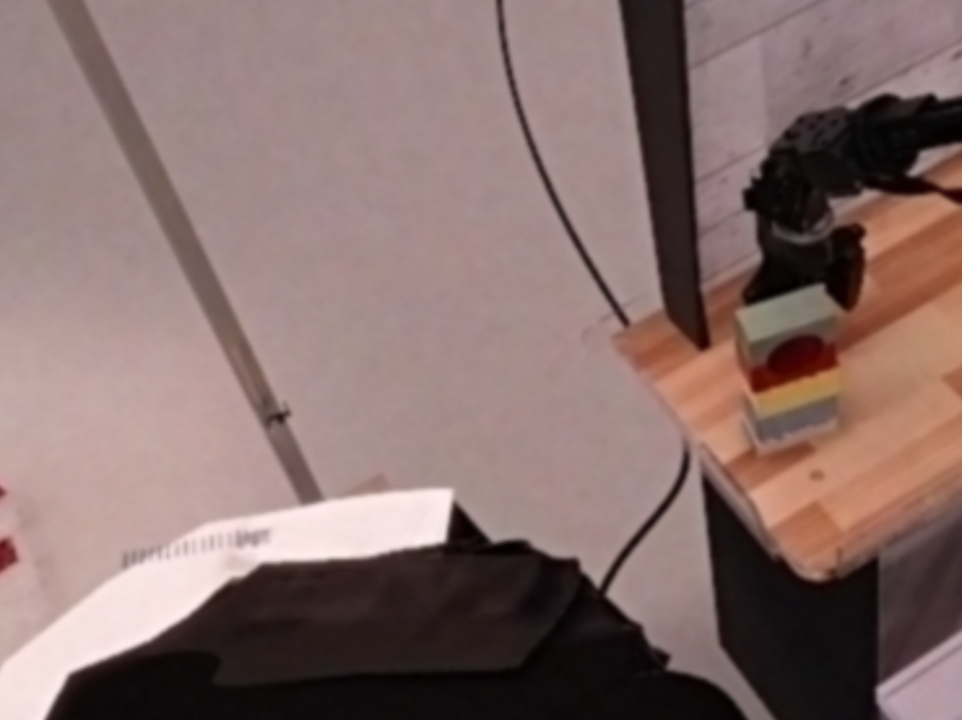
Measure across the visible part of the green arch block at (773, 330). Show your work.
Real span ~ 6.5 cm
Opposite edges: (738, 342), (834, 310)
Span in the image = sqrt((834 - 738)**2 + (342 - 310)**2) = 101 px
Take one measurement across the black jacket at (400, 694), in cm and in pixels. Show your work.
Real span ~ 47.9 cm
Opposite edges: (72, 672), (746, 719)
Span in the image = sqrt((746 - 72)**2 + (719 - 672)**2) = 676 px
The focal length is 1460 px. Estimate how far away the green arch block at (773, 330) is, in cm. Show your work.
Depth = focal length * real span / span in the image = 1460 * 6.5 / 101 = 94.0 cm
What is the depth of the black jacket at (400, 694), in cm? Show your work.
Depth = focal length * real span / span in the image = 1460 * 47.9 / 676 = 103.5 cm
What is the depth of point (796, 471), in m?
1.014
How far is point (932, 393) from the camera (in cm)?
103.6
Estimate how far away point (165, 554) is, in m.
1.131
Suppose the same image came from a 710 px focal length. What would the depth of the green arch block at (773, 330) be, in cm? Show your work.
Depth = focal length * real span / span in the image = 710 * 6.5 / 101 = 45.7 cm
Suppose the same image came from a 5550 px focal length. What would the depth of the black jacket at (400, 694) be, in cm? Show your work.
Depth = focal length * real span / span in the image = 5550 * 47.9 / 676 = 393.3 cm
